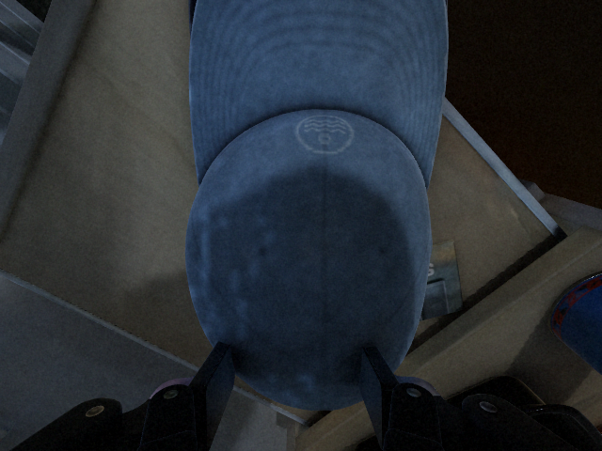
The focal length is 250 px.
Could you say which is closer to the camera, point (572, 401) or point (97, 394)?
point (572, 401)

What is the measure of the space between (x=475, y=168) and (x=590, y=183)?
0.297m

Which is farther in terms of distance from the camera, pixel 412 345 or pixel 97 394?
pixel 97 394

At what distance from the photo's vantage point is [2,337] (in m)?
0.272

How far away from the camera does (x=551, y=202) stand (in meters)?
0.229

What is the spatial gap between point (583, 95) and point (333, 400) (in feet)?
1.195

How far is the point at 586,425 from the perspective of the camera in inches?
7.56

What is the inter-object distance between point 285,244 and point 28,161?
0.732 feet

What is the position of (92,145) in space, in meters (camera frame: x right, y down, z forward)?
(-0.155, -0.060, 0.189)

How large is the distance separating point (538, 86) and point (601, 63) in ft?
0.238

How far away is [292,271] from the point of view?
0.101 m

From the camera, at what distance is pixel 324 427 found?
0.281 meters

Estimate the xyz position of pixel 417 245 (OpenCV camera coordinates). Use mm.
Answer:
(55, 10, 121)

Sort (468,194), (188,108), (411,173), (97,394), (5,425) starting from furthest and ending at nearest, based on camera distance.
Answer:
1. (97,394)
2. (5,425)
3. (468,194)
4. (188,108)
5. (411,173)

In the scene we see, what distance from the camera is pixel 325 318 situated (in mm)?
102

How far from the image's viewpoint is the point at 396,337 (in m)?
0.116

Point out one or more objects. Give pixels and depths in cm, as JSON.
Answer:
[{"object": "light blue cap", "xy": [324, 146], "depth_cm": 11.6}]

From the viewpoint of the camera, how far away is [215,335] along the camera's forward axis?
0.115 meters
